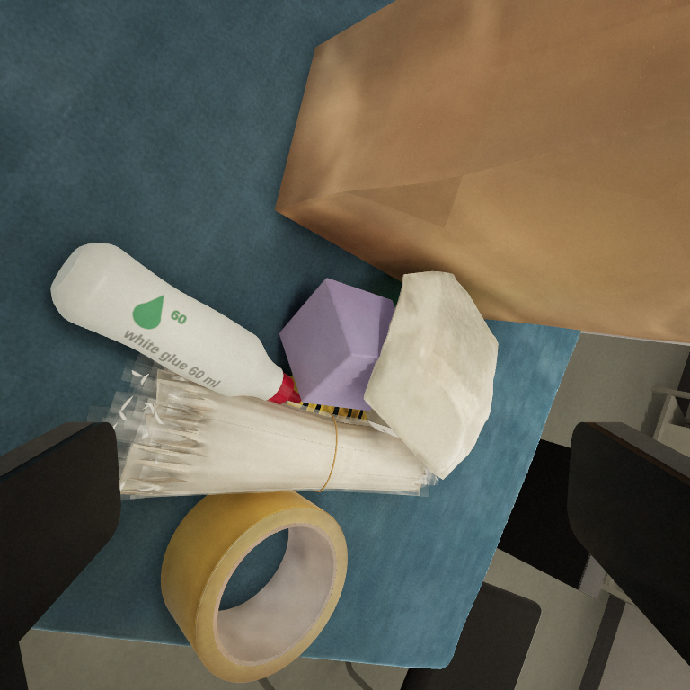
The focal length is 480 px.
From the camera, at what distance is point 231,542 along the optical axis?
240 mm

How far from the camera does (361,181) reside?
222 mm

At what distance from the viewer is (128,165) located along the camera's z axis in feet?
0.75

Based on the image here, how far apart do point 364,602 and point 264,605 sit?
113 mm

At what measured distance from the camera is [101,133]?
220 millimetres

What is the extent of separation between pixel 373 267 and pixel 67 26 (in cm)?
21.1

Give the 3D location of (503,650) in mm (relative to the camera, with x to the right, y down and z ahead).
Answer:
(356, 685, 1068)

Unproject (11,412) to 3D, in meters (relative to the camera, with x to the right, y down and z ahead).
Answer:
(-0.149, 0.030, 0.212)

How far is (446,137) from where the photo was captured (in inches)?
7.47

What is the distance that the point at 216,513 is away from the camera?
0.860ft

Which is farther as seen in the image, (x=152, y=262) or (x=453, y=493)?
(x=453, y=493)

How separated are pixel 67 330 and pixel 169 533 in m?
0.13

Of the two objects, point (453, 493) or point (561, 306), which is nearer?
point (561, 306)

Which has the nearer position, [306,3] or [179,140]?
[179,140]

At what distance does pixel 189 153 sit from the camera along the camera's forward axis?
24.6 centimetres

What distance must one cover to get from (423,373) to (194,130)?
180mm

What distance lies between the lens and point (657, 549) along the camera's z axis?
6.5 cm
